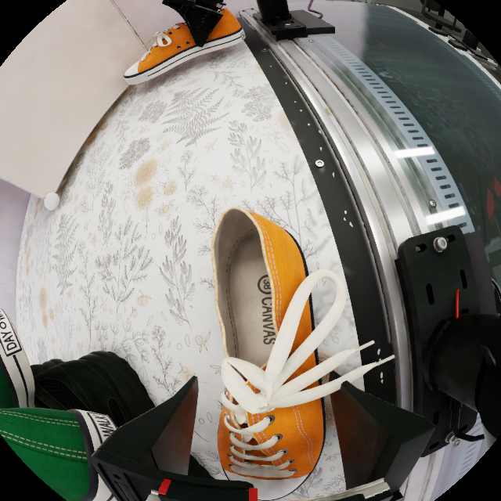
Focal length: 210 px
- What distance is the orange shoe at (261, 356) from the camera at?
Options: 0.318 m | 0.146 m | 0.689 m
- 0.146 m
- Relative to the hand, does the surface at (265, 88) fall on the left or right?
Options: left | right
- right
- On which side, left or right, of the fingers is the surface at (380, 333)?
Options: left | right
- right
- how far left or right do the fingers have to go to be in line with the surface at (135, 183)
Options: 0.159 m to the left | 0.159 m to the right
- 0.159 m to the left
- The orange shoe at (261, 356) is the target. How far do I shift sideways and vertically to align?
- 0.001 m to the left and 0.018 m up
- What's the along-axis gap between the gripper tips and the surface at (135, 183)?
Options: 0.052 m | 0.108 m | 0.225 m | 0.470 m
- 0.108 m
